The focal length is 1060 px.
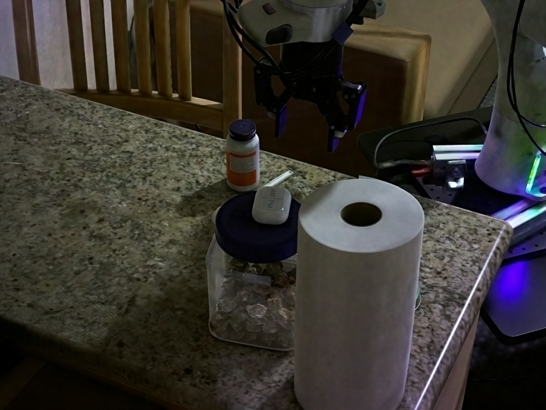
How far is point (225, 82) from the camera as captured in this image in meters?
2.162

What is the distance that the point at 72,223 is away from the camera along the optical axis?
1.563 m

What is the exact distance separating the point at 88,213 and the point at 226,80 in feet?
2.168

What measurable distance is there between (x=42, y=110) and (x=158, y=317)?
1.790 ft

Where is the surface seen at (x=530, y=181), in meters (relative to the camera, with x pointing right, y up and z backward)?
(0.449, 0.041, -1.844)

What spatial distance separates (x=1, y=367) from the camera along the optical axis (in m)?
1.458

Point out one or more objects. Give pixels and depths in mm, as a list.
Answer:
- white paper towel roll (334, 319): 1158 mm
- wooden chair (123, 95): 2262 mm
- white pill box (277, 210): 1281 mm
- bottle (243, 164): 1588 mm

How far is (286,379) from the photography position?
132.8cm

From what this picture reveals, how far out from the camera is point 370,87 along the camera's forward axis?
8.347ft

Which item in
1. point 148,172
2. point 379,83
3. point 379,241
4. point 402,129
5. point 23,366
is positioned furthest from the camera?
point 379,83

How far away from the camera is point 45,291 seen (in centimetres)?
145.1

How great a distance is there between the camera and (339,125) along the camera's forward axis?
131.5 centimetres

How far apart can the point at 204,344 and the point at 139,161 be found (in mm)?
414

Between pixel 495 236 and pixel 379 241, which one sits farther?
pixel 495 236

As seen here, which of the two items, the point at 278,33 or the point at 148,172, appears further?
the point at 148,172

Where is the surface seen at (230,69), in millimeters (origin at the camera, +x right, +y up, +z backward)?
(-85, 274, -2145)

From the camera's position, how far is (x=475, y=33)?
9.908 ft

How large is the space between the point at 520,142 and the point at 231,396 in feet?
2.553
